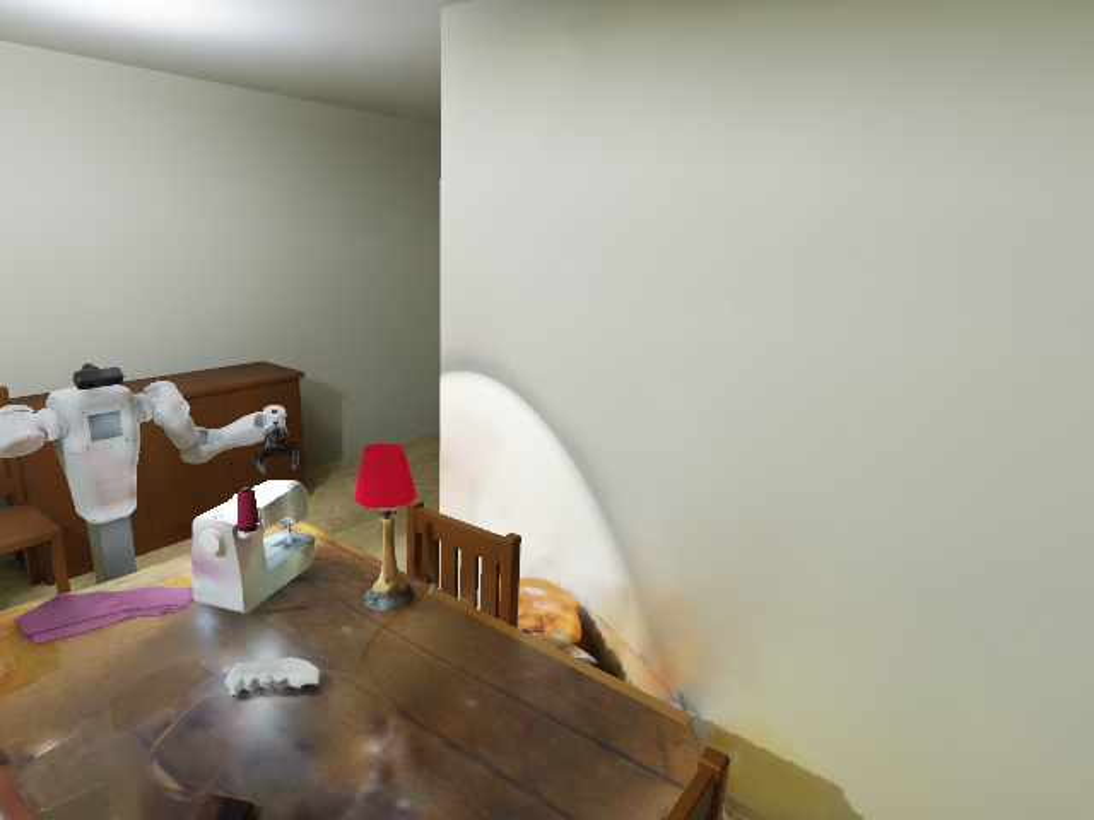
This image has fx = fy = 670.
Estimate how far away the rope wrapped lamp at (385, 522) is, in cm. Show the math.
Physical size: about 47.6 cm
Edges: (385, 444), (385, 611)
Apparent size = 611 - 444 = 167 px
Distance = focal length * physical size / apparent size = 670 * 47.6 / 167 = 191.0 cm
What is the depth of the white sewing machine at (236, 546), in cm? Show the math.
Physical size: about 36.2 cm
Edges: (193, 546), (314, 546)
Apparent size = 314 - 193 = 121 px
Distance = focal length * physical size / apparent size = 670 * 36.2 / 121 = 200.4 cm
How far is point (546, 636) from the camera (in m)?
2.250
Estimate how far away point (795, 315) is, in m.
1.804
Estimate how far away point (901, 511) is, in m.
1.729
